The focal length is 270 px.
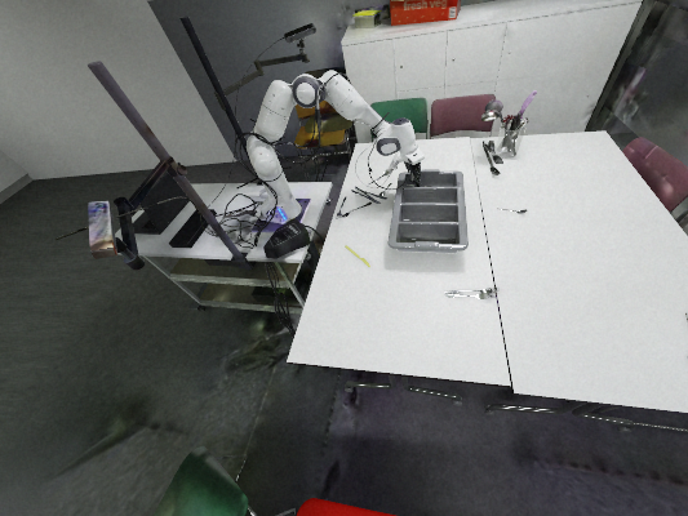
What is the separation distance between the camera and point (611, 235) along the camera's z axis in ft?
3.386

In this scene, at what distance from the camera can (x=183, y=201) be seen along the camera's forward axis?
5.702 feet

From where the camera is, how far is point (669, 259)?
91.6cm

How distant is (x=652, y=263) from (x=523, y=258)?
1.458ft

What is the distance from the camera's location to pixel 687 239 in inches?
37.36

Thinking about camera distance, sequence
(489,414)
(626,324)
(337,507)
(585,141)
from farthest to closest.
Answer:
(585,141) > (489,414) > (337,507) > (626,324)

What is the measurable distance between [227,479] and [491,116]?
1.955m

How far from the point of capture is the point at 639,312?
83.1cm

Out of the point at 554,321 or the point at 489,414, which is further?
the point at 489,414

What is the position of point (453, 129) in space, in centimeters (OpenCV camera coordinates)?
(91.1, -105.3, 215.1)

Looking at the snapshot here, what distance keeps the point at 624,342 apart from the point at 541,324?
23.3 centimetres

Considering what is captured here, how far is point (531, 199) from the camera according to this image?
4.088 feet

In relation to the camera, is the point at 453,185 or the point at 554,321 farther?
the point at 453,185

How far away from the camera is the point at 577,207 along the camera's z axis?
3.800 feet

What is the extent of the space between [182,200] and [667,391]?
2.255m

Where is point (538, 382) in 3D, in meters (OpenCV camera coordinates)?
(0.599, 0.380, 0.780)

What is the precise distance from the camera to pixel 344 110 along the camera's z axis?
1.107 meters

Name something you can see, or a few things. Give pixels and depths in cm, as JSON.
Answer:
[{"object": "clear utensil jar", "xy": [513, 138], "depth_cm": 138.6}, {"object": "plum chair", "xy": [465, 118], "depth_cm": 206.2}, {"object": "grey utensil holder", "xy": [426, 223], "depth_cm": 115.2}, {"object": "green chair", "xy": [196, 489], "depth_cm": 105.2}]
